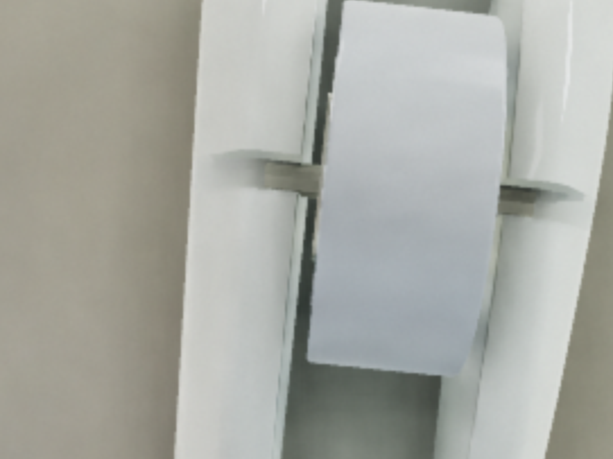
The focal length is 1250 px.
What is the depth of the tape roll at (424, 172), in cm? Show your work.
Actual size ~ 4.1 cm
Edge pixels: (391, 370), (429, 9)
Size in pixels = sqrt((429 - 391)**2 + (370 - 9)**2) = 363 px
Distance from the camera = focal length * actual size / size in pixels = 1250 * 4.1 / 363 = 14.1 cm
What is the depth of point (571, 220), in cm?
15.3
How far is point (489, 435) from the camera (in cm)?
15.0
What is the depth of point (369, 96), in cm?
13.0
